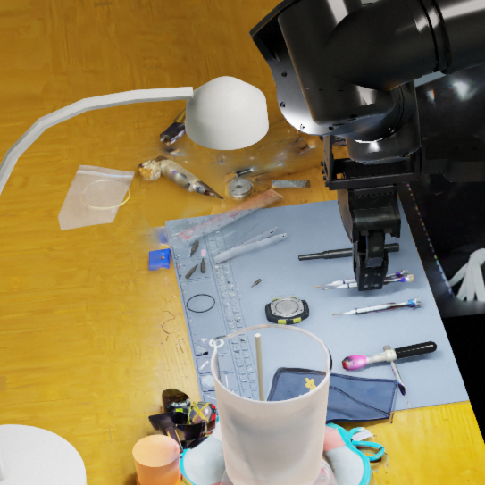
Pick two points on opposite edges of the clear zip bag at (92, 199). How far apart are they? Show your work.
Physical size ≈ 7.1 cm
Endpoints: (66, 196), (122, 204)
Size in pixels = √((122 − 66)² + (204 − 196)²) = 57 px
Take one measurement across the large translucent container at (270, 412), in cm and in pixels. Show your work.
Physical size ≈ 10.7 cm
Endpoints: (217, 412), (326, 412)
Size in pixels = 326 − 217 = 109 px
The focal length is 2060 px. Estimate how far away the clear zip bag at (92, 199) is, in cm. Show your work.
Distance = focal length × physical size / size in pixels = 2060 × 7.1 / 57 = 256.6 cm
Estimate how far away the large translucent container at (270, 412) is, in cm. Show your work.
Distance = focal length × physical size / size in pixels = 2060 × 10.7 / 109 = 202.2 cm
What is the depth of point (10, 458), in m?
2.103
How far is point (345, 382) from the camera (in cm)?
222.7
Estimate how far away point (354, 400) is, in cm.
220.1
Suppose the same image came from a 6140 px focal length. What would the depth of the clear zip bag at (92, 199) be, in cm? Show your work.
Distance = focal length × physical size / size in pixels = 6140 × 7.1 / 57 = 764.8 cm
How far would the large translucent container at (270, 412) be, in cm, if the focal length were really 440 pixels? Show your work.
Distance = focal length × physical size / size in pixels = 440 × 10.7 / 109 = 43.2 cm
